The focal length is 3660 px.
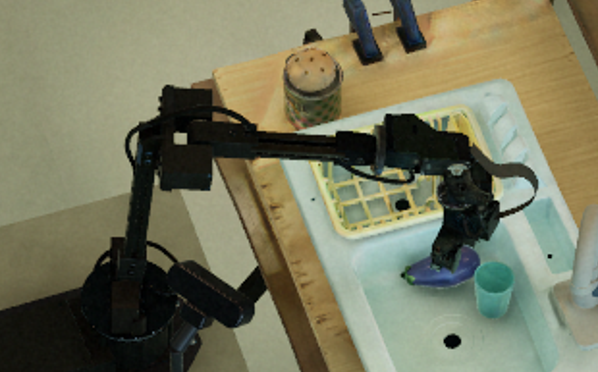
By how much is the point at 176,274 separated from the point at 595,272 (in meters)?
0.469

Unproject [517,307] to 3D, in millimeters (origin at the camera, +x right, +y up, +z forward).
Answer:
(226, -126, 3793)

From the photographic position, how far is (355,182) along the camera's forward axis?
3872 mm

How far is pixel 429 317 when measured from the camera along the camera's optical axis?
3789 millimetres

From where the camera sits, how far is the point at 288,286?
385.7cm

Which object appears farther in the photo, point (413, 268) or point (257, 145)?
point (413, 268)

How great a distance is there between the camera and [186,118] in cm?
353.4

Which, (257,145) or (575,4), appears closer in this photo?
(257,145)

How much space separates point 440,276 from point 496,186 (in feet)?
0.372

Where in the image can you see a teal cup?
[489, 282]

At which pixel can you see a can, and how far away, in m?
[303, 116], 3.937 m

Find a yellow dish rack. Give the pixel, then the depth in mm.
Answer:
[346, 228], 3838 mm

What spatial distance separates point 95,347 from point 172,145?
0.345m

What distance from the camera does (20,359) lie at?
3753mm

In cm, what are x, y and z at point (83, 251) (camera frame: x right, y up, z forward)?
(-22.9, -7.0, 389.3)

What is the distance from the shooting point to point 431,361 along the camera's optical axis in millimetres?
3757

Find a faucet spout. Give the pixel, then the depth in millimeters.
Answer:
(581,286), 3565 millimeters

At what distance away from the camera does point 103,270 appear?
12.398 feet

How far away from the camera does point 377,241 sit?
3.776 m

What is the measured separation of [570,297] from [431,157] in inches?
10.88
